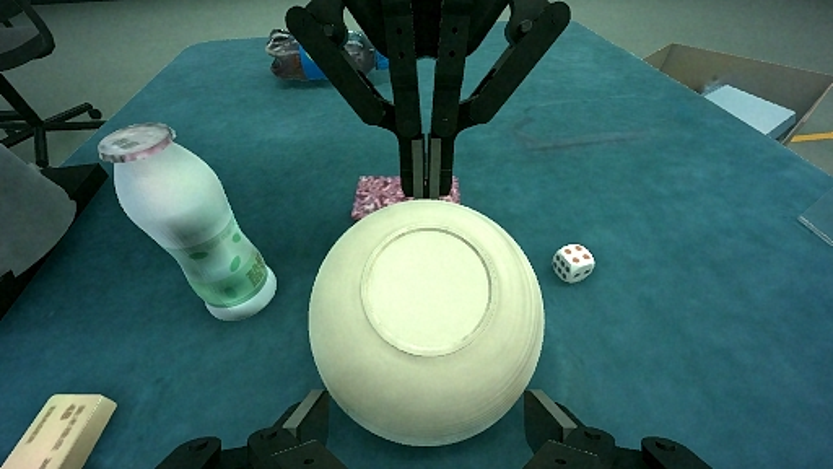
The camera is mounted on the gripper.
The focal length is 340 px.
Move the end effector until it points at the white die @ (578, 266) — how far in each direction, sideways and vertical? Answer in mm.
Right by 92 millimetres and up by 63 millimetres.
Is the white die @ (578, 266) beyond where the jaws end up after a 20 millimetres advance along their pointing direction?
Yes.
